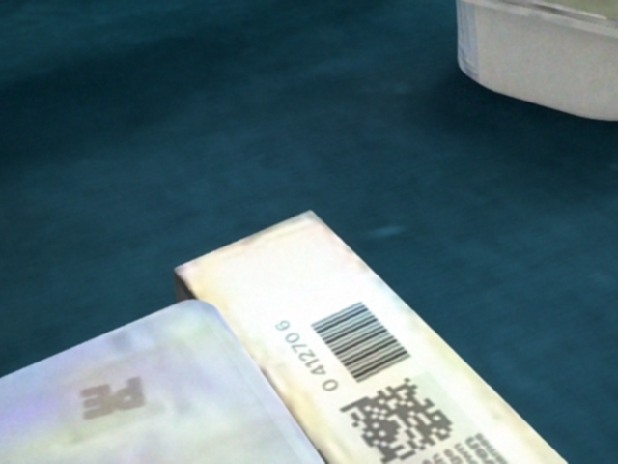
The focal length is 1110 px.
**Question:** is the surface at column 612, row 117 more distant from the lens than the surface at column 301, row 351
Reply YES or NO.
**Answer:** YES.

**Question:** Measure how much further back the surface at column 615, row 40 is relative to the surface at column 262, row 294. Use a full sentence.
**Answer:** The camera's distance to the surface at column 615, row 40 is greater than its distance to the surface at column 262, row 294 by 171 millimetres.

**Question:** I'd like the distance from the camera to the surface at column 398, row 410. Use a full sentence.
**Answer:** Along the camera's viewing axis, the surface at column 398, row 410 is 283 millimetres out.

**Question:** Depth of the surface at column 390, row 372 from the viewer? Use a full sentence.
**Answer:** The surface at column 390, row 372 is at a depth of 294 millimetres.

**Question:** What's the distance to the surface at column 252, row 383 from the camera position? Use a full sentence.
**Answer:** The z-distance from the camera to the surface at column 252, row 383 is 259 millimetres.

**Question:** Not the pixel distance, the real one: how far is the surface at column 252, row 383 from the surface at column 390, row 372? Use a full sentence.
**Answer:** Between the surface at column 252, row 383 and the surface at column 390, row 372, the distance is 49 millimetres.

